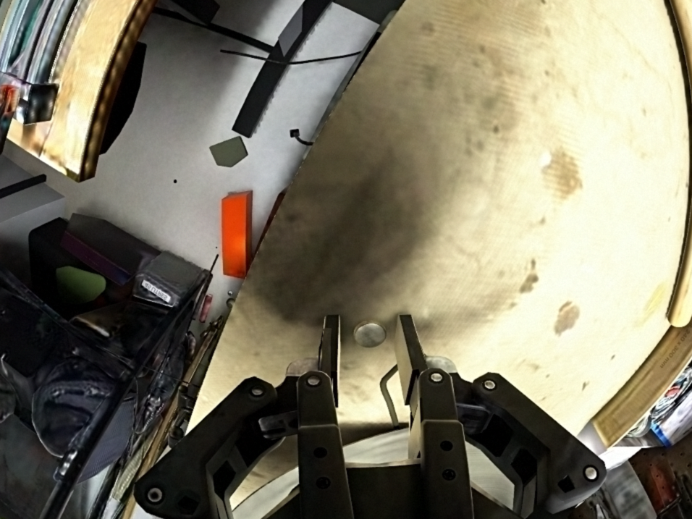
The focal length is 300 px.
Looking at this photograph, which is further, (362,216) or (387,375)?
(387,375)

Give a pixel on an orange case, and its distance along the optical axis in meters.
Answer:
(241,221), 0.982 meters

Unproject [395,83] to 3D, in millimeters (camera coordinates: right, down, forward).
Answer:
(18, -64, 96)

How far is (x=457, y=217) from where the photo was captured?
4.61 inches

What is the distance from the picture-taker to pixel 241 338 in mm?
143

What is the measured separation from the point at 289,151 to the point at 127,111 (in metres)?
0.718

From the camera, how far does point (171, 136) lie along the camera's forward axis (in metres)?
0.918

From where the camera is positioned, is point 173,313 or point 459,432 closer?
point 459,432

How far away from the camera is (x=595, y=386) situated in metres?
0.173

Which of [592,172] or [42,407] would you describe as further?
[42,407]

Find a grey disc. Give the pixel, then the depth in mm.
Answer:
(368, 329), 136 mm

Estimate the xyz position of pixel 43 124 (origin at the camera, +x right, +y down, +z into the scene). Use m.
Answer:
(-0.329, -0.149, 0.184)

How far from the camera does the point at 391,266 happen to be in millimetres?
126

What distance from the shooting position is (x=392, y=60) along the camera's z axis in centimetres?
9.2

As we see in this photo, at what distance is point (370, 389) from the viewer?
0.158 meters

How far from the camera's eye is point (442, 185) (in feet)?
0.367

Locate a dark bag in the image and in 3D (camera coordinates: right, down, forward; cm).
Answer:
[65,410], at (-65.0, 34.5, 41.6)

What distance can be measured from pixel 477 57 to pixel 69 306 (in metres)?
1.449

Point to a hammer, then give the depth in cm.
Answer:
(683, 304), 12.4 cm

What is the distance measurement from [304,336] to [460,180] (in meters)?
0.100

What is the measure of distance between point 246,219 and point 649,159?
3.373 ft
